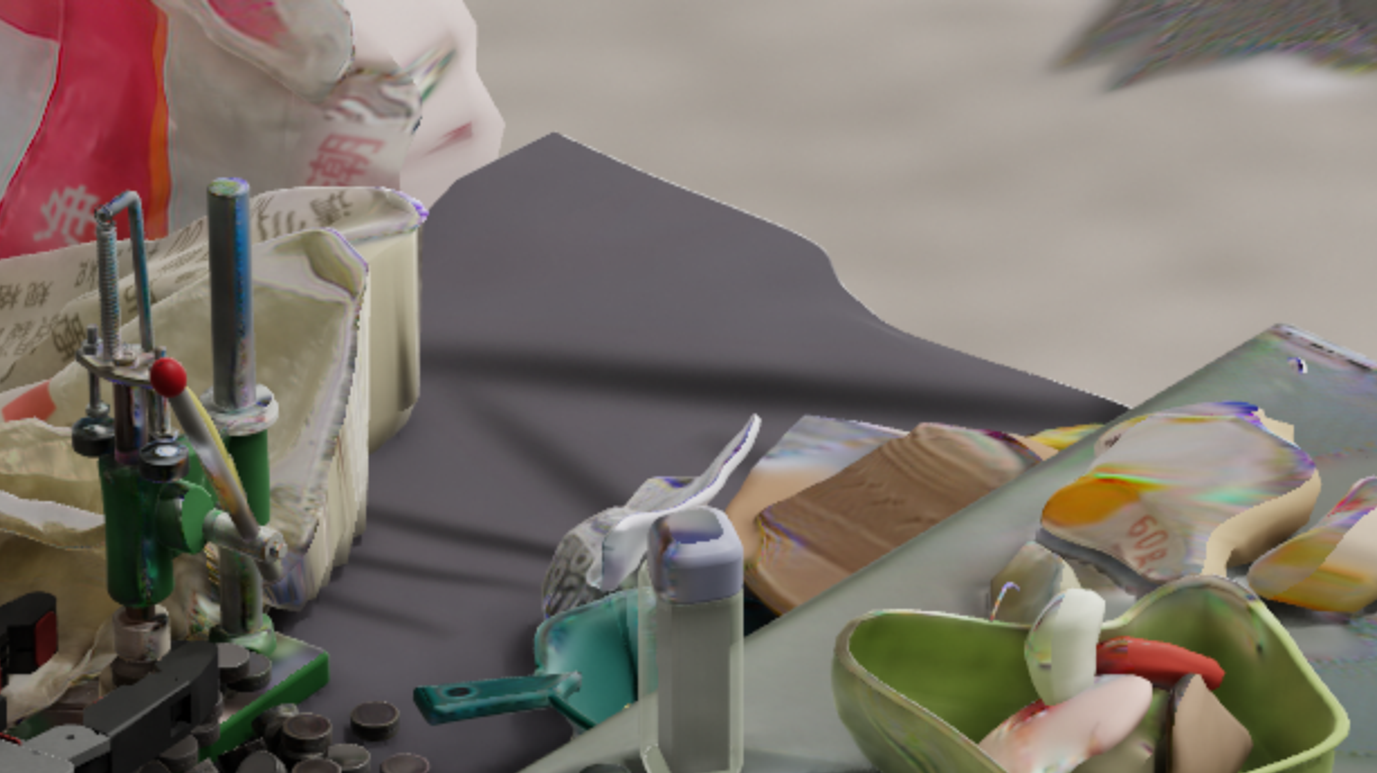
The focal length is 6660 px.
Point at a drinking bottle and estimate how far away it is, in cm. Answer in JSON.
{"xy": [690, 659], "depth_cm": 408.3}
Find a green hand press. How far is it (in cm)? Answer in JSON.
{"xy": [151, 515], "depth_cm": 444.0}
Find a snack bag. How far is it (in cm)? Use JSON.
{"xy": [1362, 551], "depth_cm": 429.9}
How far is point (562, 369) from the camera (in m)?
5.005
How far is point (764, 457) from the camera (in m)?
4.667
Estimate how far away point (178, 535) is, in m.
4.438
